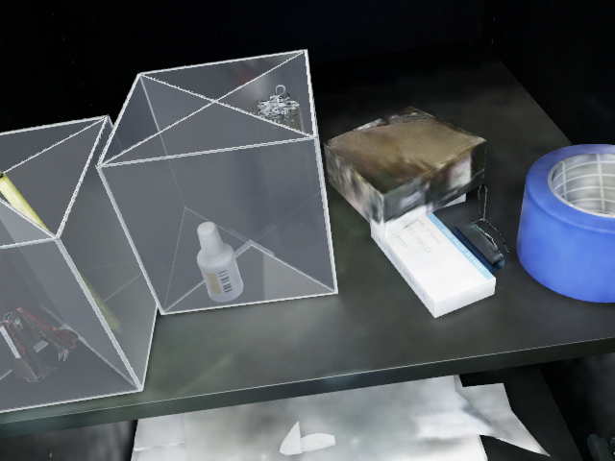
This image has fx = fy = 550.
Q: Tell me if the cardboard box @ <400, 180> is beyond 28 centimeters from the camera.
1) Yes
2) No
A: 1
Q: What's the range from the camera to the spot at pixel <484, 65>?
1) 108.5 centimeters
2) 157.7 centimeters
3) 74.7 centimeters
A: 3
Q: Quick one: depth of the spot at pixel <330, 149>?
1) 51.3 centimeters
2) 36.1 centimeters
3) 25.4 centimeters
A: 1
Q: Report the depth value at the spot at pixel <502, 424>.
1) 72.2 centimeters
2) 150.7 centimeters
A: 1
Q: How far is the clear plastic box @ <264, 230> from where the picture was taken?
1) 41.4 centimeters
2) 79.9 centimeters
A: 1
Q: The spot at pixel <472, 326> nearer to the lens than the spot at pixel <262, 29>?
1) No
2) Yes
A: 2
